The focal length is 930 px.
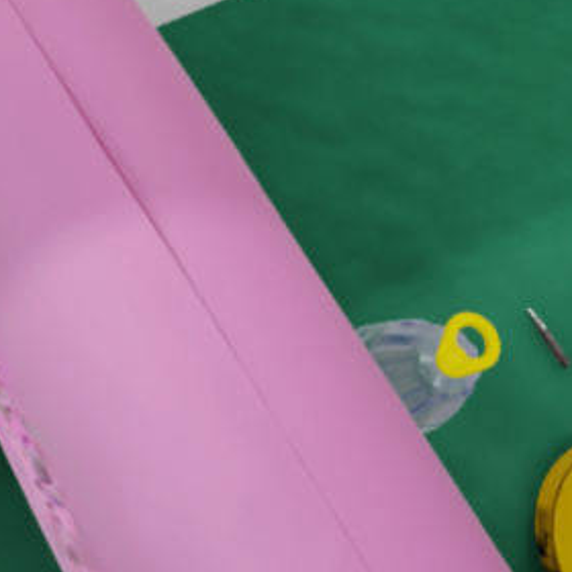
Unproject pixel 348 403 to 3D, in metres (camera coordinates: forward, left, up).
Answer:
(0.293, -0.018, -0.034)

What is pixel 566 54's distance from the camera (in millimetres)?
459

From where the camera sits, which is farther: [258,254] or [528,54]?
[528,54]

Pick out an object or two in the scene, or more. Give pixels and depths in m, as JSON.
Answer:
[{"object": "pink roll", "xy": [154, 305], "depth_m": 0.271}]

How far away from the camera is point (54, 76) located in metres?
0.282

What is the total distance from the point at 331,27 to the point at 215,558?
0.866 ft

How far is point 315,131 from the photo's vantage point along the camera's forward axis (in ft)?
1.387

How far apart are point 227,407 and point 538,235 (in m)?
0.215

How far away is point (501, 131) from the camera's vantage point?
0.442 meters

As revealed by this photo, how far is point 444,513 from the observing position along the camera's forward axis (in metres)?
0.299

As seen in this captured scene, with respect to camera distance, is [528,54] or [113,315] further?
[528,54]

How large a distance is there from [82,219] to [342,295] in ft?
0.536

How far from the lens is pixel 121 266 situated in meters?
0.271

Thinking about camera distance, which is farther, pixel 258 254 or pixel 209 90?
pixel 209 90

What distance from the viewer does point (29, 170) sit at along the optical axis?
270 millimetres

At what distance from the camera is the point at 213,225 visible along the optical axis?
0.292 meters

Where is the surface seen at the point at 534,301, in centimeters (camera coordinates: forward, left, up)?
(42.8, -10.6, -0.5)

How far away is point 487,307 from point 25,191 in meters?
0.226
